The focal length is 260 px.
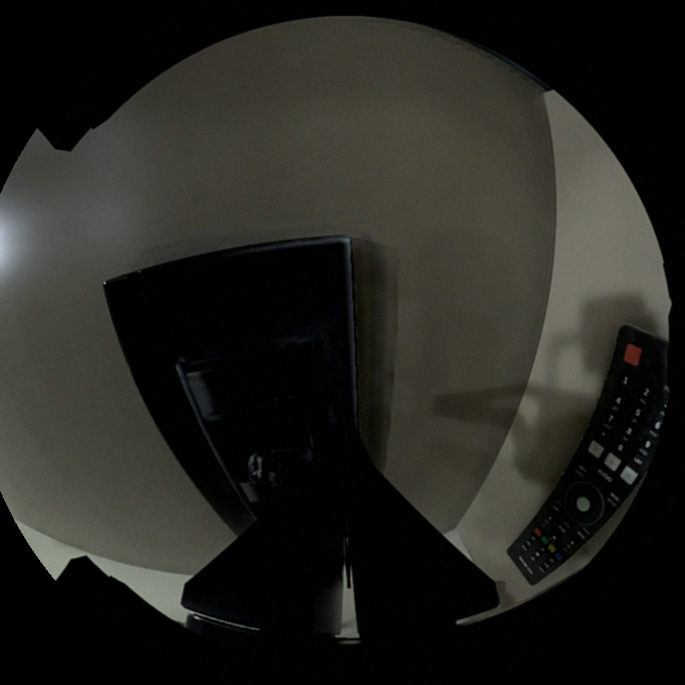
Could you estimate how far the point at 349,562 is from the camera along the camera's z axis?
0.063 m

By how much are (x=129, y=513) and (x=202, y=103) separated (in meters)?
0.269

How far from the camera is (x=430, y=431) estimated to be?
14.8cm

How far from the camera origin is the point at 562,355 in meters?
0.126

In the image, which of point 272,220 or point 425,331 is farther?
point 425,331

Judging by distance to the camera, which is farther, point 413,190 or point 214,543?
point 214,543

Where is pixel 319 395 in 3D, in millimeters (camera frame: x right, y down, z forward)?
(-10, 23, 107)

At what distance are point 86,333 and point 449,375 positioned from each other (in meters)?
0.186

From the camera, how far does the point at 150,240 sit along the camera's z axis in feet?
0.240

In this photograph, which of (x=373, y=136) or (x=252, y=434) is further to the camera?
(x=252, y=434)

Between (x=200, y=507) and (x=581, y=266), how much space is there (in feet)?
0.958

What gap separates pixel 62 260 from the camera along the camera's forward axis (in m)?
0.061

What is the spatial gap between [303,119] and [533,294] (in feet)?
0.506

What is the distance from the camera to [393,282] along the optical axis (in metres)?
0.104

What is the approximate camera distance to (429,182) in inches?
3.52

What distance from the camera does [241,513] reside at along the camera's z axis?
0.133 metres

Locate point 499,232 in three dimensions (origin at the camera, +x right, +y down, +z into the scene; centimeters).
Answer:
(8.0, -5.6, 10.6)

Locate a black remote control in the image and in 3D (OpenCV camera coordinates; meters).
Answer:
(611, 428), at (0.141, 0.045, 0.076)
